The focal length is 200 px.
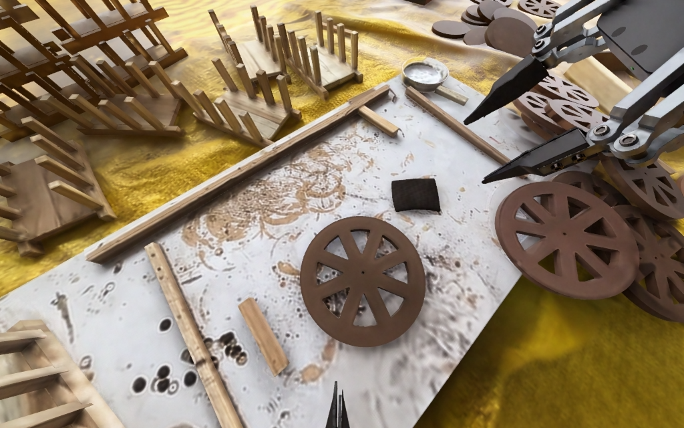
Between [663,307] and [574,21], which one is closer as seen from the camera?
[574,21]

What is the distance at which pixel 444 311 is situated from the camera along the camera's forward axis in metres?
0.198

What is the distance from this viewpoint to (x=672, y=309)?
7.94 inches

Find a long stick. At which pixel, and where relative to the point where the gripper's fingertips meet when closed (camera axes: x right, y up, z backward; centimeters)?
(176, 206), offset (-18.8, 10.1, -11.7)

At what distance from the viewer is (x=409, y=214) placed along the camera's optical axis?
245 millimetres

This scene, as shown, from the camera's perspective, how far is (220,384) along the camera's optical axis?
17.0cm

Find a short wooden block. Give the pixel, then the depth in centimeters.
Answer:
[266, 338], 17.7 centimeters

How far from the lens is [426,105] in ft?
1.061

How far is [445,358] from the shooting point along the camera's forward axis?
18.2 centimetres

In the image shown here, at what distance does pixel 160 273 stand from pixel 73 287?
9.1 centimetres

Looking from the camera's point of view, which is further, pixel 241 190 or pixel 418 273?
pixel 241 190

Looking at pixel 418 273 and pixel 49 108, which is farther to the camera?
pixel 49 108

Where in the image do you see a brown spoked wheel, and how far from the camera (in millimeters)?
(321, 316), 188 millimeters

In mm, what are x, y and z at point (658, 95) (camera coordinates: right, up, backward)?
(153, 57, -96)

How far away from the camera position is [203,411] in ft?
0.541

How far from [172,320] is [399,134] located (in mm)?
357

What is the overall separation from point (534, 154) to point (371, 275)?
0.528 feet

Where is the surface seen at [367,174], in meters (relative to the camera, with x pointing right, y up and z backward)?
(0.035, 0.054, -0.271)

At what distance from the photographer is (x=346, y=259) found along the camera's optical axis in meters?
0.211

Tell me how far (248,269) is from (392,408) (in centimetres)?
18.3
